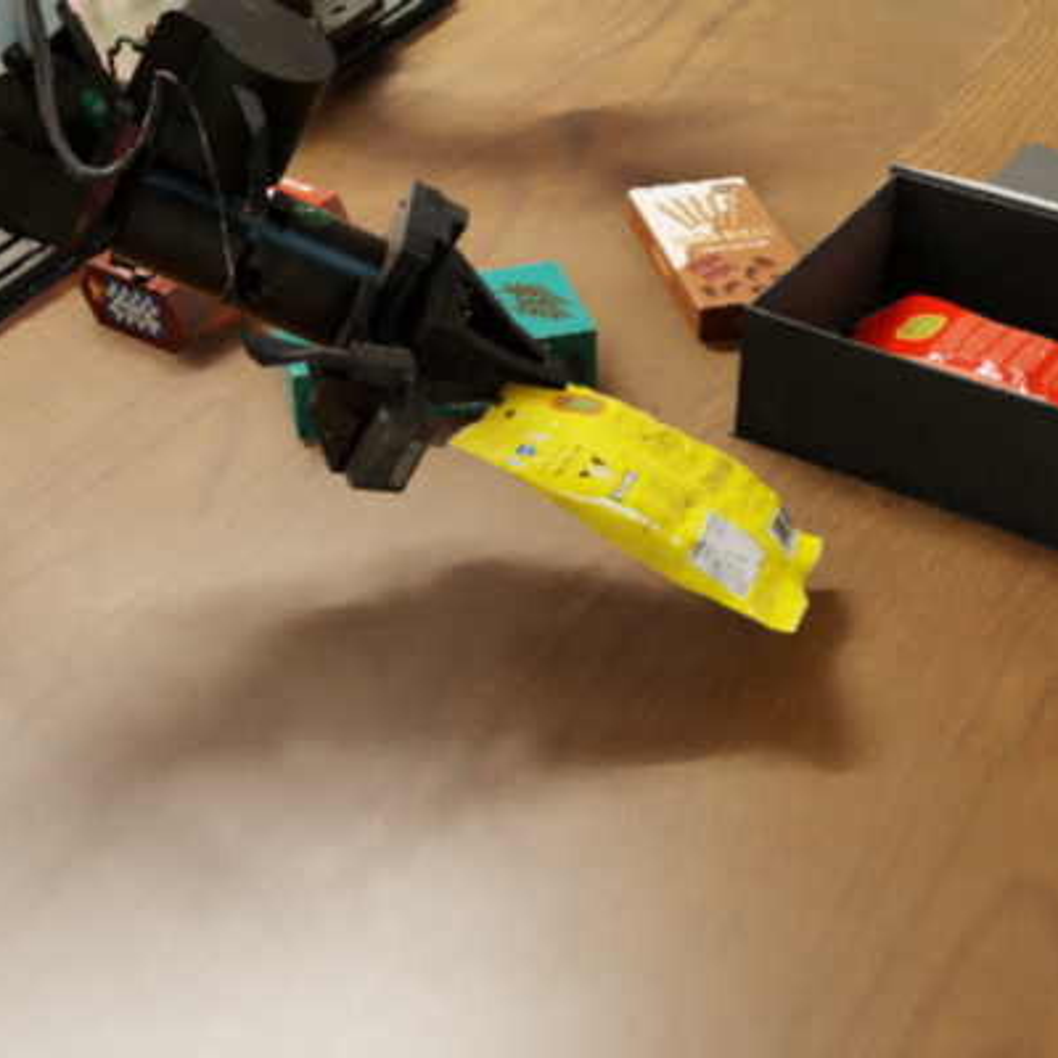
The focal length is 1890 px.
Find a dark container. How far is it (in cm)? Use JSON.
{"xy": [810, 398], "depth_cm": 95.4}
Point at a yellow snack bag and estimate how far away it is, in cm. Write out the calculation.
Location: (723, 525)
Edge pixels: (497, 396), (806, 581)
Span in the image = √((806 − 497)² + (581 − 396)²) = 360 px
True span ≈ 16.1 cm
Depth = focal length × true span / span in the image = 1890 × 16.1 / 360 = 84.5 cm
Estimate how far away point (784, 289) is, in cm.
98.0
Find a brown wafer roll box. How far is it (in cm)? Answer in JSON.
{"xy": [702, 263], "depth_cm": 109.6}
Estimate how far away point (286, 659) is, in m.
0.846
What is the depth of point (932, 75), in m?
1.373
